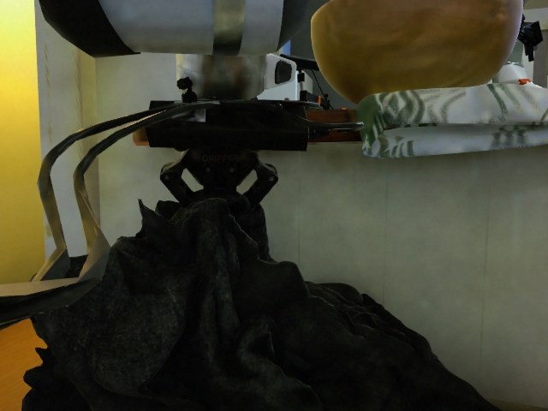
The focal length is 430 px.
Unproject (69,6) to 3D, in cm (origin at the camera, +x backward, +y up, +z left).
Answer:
(-25.6, 11.9, 12.2)

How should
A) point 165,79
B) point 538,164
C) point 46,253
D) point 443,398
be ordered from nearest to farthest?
1. point 443,398
2. point 538,164
3. point 165,79
4. point 46,253

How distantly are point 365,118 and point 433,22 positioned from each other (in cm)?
12.9

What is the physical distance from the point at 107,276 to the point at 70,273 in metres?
0.034

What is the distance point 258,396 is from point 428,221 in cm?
32.7

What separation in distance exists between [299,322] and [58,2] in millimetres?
324

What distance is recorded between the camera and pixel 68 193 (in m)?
0.688

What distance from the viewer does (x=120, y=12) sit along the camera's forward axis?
0.266 m

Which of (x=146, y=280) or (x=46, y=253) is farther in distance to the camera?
(x=46, y=253)

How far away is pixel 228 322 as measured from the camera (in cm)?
41.1

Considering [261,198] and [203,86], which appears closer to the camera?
[203,86]

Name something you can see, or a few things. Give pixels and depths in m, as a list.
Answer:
- patterned towel (419, 124): 0.464 m

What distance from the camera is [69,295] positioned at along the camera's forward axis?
0.308 feet

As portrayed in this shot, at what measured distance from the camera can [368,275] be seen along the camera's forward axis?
0.603 m

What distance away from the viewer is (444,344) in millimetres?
582

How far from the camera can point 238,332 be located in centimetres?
41.1

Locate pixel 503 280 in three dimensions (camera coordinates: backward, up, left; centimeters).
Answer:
(-55.5, -9.7, -29.7)

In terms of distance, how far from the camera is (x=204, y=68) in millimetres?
381
